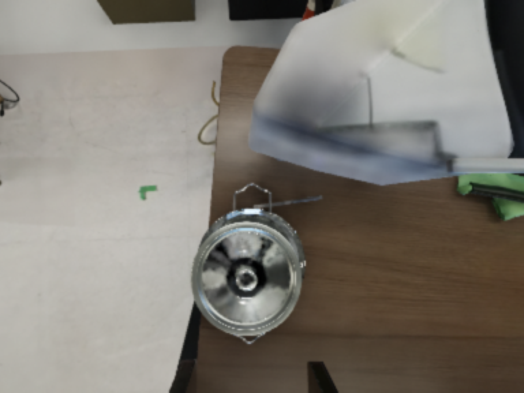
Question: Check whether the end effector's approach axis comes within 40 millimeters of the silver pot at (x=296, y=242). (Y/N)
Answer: N

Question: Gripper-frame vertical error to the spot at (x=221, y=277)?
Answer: up 24 millimeters

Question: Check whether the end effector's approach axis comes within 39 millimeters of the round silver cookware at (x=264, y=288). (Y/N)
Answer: Y

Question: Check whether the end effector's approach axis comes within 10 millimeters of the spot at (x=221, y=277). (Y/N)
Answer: N

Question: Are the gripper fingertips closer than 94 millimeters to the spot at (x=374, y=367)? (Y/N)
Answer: N

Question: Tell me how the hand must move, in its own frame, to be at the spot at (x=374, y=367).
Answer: right 130 millimeters / down 77 millimeters / forward 115 millimeters

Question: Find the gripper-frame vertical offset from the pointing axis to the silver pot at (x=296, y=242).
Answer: up 54 millimeters

